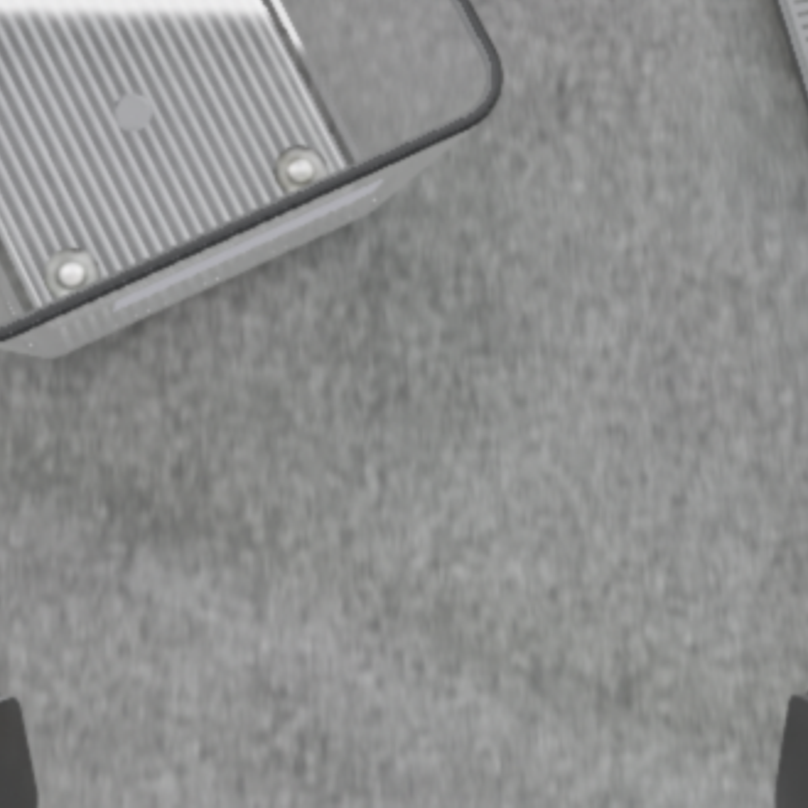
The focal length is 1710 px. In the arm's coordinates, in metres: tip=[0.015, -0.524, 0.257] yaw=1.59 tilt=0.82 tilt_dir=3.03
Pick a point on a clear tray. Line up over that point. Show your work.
Clear tray: pixel (185, 151)
Going straight down, the gripper lands at: (284, 718)
Gap right in the image ≈ -0.024 m
Gap up in the image ≈ 0.114 m
Image right, in the arm's axes = (cos(yaw), sin(yaw)) = (cos(1.59), sin(1.59)) = (-0.019, 1.000)
Image up, in the arm's axes = (-sin(yaw), cos(yaw)) = (-1.000, -0.019)
Move = gap right · image right + gap up · image up = -0.024 · (-0.019, 1.000) + 0.114 · (-1.000, -0.019) = (-0.114, -0.026) m
Target = tip + move = (0.015, -0.524) + (-0.114, -0.026) = (-0.099, -0.550) m
Length of the move = √((-0.114)² + (-0.026)²) = 0.117 m
Lined up before the move (within 0.02 m)? 0.117 ≥ 0.02, so no
